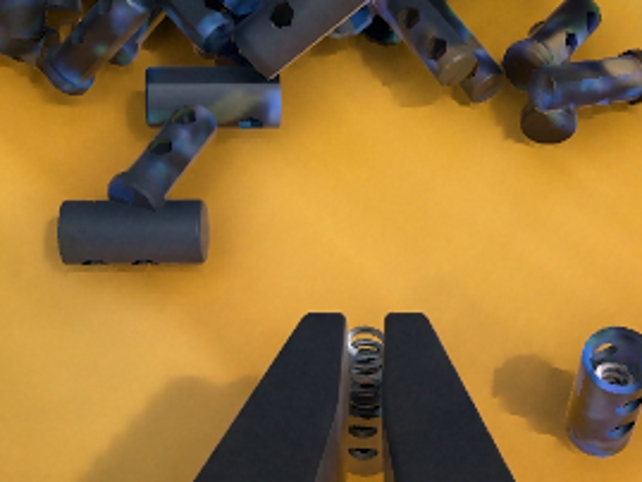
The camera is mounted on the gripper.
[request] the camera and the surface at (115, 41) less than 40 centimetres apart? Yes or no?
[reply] Yes
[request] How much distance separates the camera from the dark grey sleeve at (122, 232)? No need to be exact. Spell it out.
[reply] Eighteen centimetres
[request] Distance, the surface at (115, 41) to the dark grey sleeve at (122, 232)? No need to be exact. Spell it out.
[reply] Three centimetres
